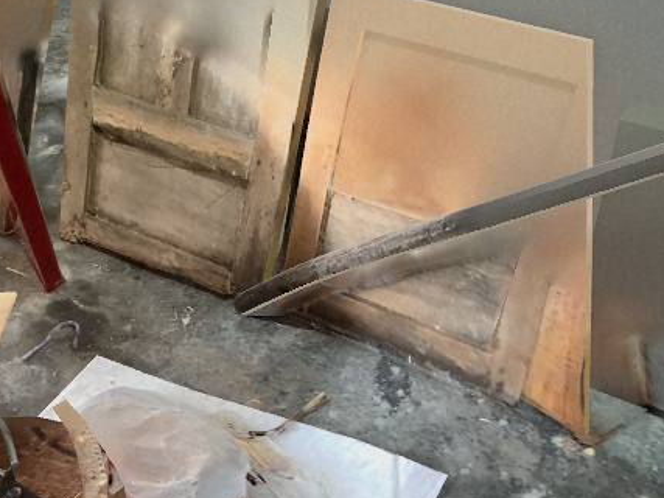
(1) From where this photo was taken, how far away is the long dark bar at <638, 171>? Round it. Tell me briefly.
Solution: About 38 in.
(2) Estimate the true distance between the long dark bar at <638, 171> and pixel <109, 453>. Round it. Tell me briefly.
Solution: roughly 25 in
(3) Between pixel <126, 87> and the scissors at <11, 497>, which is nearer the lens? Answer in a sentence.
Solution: Pretty sure it's the scissors at <11, 497>.
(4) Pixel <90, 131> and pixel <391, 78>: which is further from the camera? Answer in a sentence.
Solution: Pixel <90, 131> is deeper.
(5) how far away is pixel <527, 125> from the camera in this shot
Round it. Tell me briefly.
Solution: Roughly 42 in.
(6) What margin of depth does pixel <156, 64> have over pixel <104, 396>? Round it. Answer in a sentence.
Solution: Depth difference is 10 in.
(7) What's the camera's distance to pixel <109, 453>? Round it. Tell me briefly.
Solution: About 37 in from the camera.
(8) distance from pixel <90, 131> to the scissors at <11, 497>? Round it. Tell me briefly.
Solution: ~28 in
